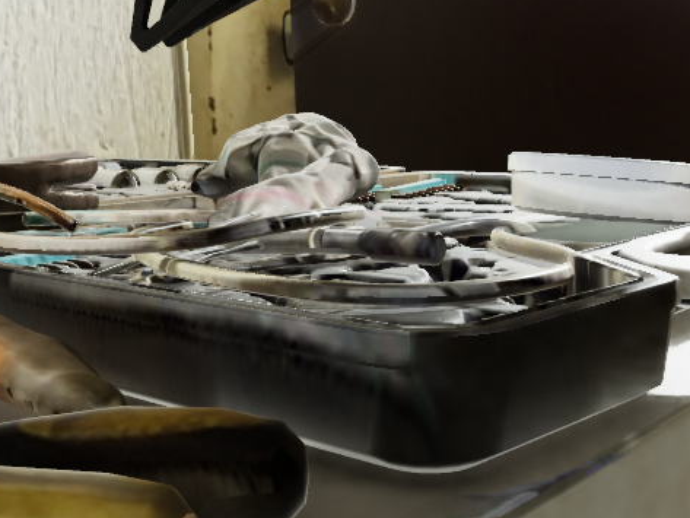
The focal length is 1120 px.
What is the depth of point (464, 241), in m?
0.518
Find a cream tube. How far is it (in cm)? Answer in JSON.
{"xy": [276, 282], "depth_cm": 34.3}
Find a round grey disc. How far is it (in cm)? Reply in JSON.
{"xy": [550, 193], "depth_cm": 49.2}
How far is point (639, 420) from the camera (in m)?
0.313
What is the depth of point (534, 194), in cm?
50.1
